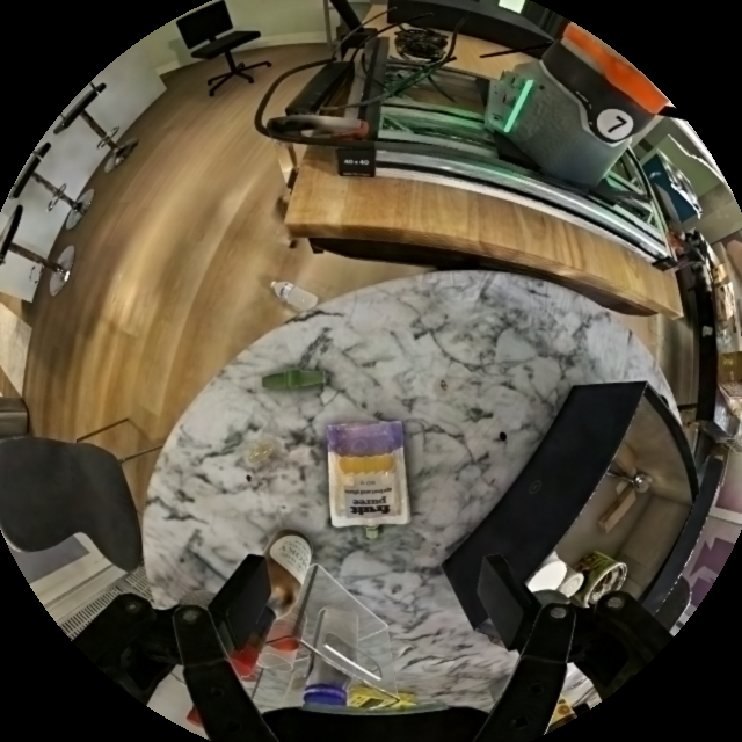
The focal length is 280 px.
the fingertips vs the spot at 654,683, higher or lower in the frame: higher
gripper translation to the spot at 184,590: left: 27 centimeters, down: 23 centimeters and forward: 17 centimeters
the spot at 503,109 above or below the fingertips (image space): above
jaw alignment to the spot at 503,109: right: 16 centimeters and up: 41 centimeters
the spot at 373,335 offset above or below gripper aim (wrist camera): up: 13 centimeters
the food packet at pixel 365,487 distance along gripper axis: 15 centimeters
